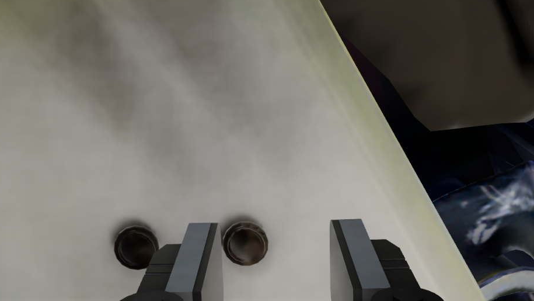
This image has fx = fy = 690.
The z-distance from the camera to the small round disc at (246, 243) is 21 cm.
